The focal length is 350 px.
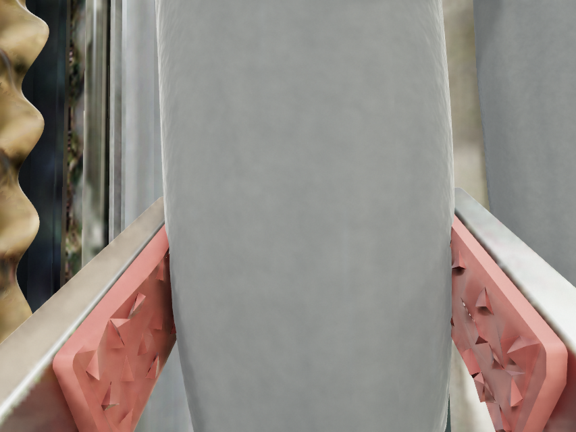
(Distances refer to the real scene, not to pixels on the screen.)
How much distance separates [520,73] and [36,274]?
0.23 meters

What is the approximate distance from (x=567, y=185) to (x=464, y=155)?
6.3 cm

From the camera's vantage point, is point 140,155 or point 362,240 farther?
point 140,155

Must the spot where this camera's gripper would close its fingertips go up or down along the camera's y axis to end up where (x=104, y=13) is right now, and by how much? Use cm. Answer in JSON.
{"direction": "up", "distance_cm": 11.2}

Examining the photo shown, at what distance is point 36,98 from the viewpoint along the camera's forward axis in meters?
0.20

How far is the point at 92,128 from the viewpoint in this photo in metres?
0.19

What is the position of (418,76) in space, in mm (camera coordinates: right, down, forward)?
(18, -19, 48)

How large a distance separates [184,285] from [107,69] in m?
0.19

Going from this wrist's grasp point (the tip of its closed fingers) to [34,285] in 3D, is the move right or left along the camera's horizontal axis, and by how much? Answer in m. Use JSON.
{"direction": "left", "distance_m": 0.137}

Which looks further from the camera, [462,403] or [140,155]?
[140,155]

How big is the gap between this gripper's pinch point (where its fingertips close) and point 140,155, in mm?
138

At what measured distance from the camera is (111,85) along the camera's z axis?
0.606 feet

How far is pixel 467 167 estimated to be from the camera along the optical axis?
0.16m

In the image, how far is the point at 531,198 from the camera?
0.346 feet

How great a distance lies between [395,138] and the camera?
4.5cm

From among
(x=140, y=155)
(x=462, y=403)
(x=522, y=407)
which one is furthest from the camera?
(x=140, y=155)

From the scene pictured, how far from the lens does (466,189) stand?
0.512ft

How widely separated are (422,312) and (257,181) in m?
0.03

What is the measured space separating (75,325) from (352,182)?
0.114 feet

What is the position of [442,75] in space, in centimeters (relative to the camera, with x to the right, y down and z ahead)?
(2.4, -2.2, 5.3)

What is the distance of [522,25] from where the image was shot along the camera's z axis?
4.24 inches

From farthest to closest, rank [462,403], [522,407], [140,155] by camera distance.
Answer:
1. [140,155]
2. [462,403]
3. [522,407]

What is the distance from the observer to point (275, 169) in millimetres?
43

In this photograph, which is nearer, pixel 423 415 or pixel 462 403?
pixel 423 415

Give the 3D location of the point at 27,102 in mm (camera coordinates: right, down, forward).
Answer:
(-125, -55, 177)

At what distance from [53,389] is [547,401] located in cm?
4.8

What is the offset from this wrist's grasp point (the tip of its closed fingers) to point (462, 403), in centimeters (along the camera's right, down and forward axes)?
(7.3, 8.1, 8.0)
